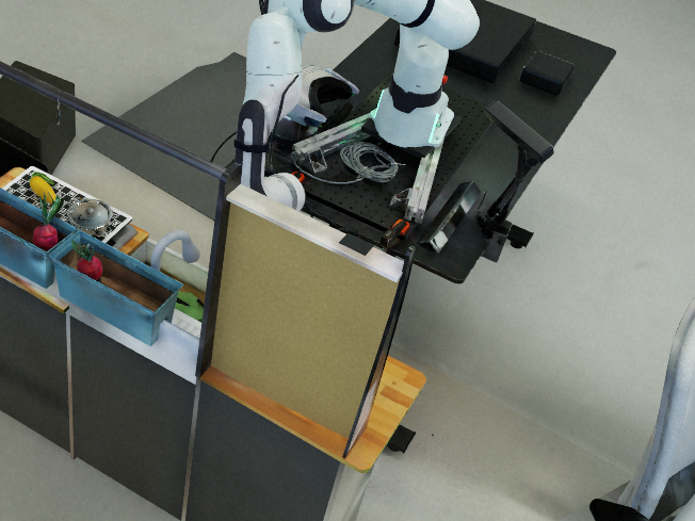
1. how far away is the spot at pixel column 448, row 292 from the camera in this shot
Roughly 3.1 m
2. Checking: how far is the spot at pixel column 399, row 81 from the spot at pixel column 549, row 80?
Roughly 0.6 m
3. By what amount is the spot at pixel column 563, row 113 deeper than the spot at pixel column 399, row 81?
Roughly 0.4 m
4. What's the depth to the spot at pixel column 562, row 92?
Roughly 2.7 m
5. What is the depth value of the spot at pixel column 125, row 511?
Roughly 2.3 m
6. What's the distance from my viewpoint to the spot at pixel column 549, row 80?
Roughly 2.7 m
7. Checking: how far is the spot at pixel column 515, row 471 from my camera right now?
Roughly 2.7 m
